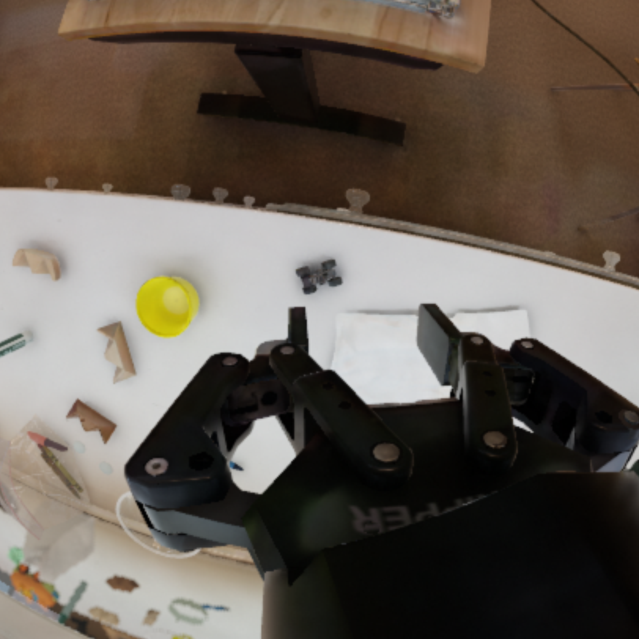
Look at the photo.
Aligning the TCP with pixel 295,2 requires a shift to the left.
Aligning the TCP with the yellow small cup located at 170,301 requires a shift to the left.
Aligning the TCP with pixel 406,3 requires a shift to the right.
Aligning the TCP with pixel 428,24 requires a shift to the right.
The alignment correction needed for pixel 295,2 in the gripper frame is 3 cm to the left and 28 cm up.
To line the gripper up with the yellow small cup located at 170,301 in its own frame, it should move 15 cm to the left and 6 cm down.
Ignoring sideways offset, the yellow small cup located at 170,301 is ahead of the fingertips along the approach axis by 19 cm.
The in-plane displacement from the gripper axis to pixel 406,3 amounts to 11 cm to the right and 27 cm up.
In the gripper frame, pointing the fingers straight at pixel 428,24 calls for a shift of 14 cm to the right and 25 cm up.
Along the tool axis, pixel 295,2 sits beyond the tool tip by 32 cm.
